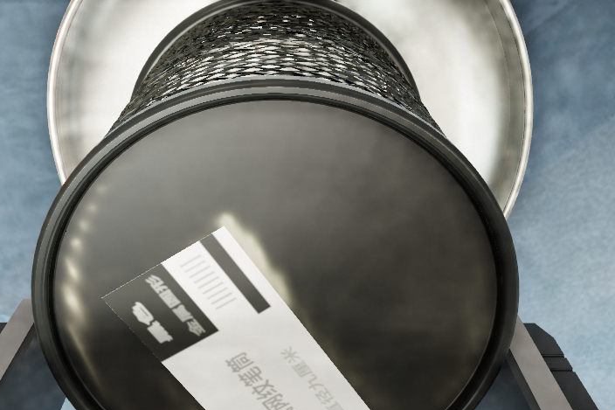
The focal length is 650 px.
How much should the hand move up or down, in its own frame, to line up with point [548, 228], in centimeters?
The gripper should go 1.3 centimetres down.
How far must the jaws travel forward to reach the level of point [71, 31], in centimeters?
Around 6.1 centimetres to go.
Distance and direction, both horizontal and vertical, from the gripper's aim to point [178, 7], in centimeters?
2.5 centimetres to the left and 5.6 centimetres up.
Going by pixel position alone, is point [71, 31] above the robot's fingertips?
Yes.
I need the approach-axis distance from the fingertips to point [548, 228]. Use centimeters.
7.0 centimetres ahead.
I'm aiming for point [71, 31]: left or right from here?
Left, I think.
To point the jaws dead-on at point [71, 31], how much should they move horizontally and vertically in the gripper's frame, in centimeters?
You'd move 5.3 centimetres to the left and 5.1 centimetres up.
